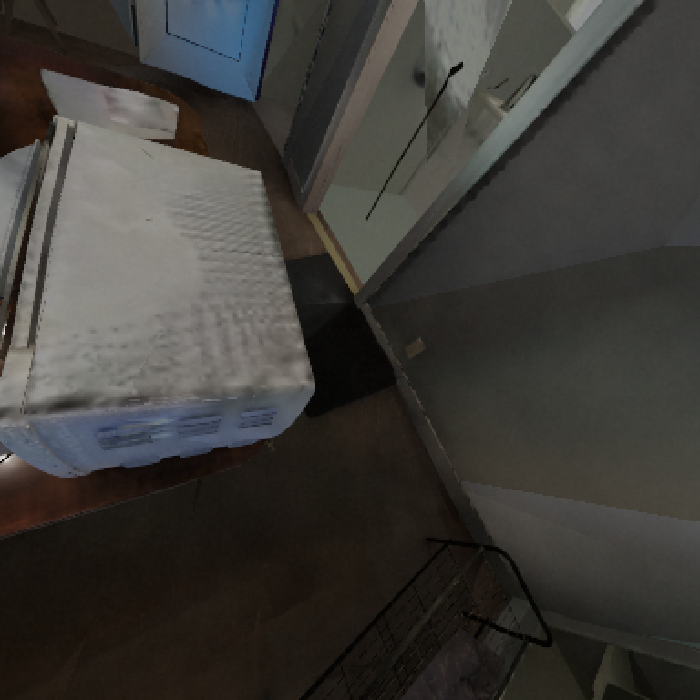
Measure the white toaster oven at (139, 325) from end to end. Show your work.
Actual span ≈ 37.1 cm
Endpoints: (108, 129), (161, 459)
Span in the image = √((161 - 108)² + (459 - 129)²) = 334 px
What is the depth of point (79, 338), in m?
0.21
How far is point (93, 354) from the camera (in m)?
0.21
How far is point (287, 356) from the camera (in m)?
0.28
